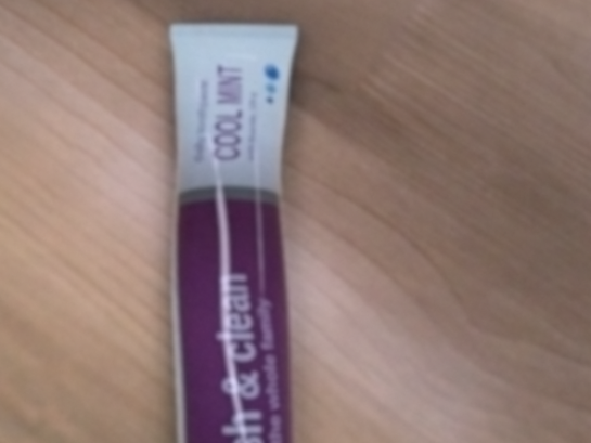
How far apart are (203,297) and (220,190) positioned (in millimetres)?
32

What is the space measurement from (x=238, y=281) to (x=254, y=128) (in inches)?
1.94

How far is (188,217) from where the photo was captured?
14.5 centimetres

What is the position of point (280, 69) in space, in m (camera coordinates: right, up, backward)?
(-0.009, 0.055, -0.168)

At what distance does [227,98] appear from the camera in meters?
0.156

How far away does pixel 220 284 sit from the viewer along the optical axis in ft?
0.452

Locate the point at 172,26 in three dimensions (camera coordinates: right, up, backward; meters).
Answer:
(-0.048, 0.072, -0.166)

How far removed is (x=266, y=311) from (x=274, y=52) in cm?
8.9

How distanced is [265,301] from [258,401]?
25 millimetres

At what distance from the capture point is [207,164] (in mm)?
147

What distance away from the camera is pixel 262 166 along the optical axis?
0.501 ft

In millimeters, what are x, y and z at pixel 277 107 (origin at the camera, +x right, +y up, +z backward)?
(-10, 40, -164)

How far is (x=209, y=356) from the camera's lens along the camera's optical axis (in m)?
0.132

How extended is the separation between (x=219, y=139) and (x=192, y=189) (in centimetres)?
1.8

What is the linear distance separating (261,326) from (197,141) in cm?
5.9

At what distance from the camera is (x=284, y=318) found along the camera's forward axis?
14.5 centimetres

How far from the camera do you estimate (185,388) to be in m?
0.132

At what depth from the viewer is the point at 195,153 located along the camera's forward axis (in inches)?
5.88
